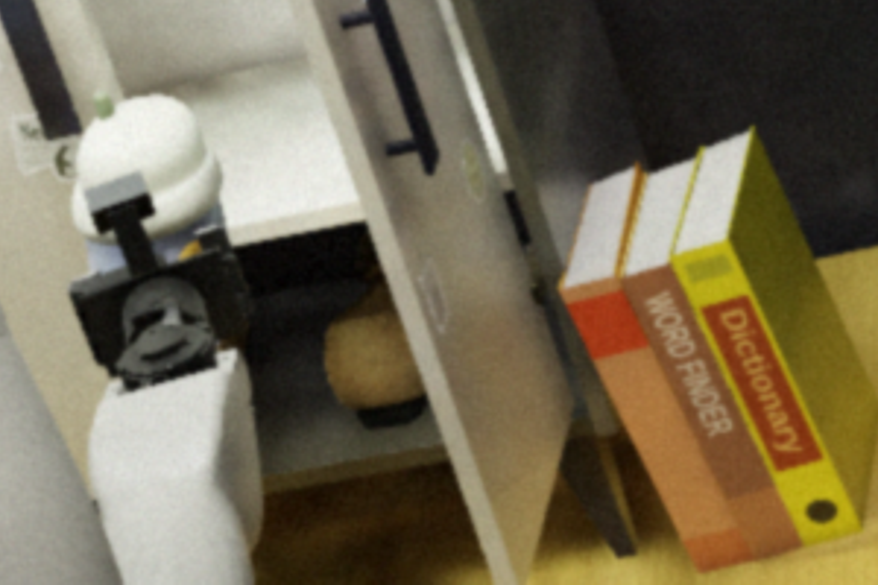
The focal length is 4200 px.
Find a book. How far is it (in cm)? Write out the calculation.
Location: (829, 390)
Endpoints: (696, 160), (863, 523)
Size in pixels = √((863 - 696)² + (523 - 160)²) = 400 px
True size ≈ 29.3 cm
Distance = focal length × true size / size in pixels = 4200 × 29.3 / 400 = 307.6 cm
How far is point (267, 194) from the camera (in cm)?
313.3
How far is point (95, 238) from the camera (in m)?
2.93
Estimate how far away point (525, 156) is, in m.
3.00
